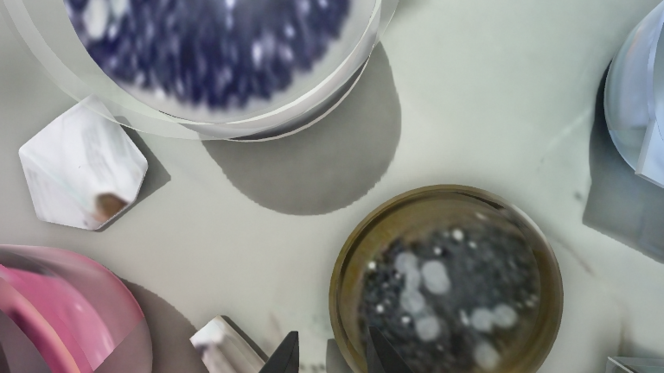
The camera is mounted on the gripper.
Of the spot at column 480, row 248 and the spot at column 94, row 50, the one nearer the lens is the spot at column 94, row 50.
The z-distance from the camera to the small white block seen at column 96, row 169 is 147 mm.
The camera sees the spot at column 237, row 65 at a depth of 88 mm.
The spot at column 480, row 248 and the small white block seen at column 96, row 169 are 185 mm apart.
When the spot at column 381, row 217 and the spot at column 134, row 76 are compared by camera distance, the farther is the spot at column 381, row 217.
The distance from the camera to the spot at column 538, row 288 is 152 mm.
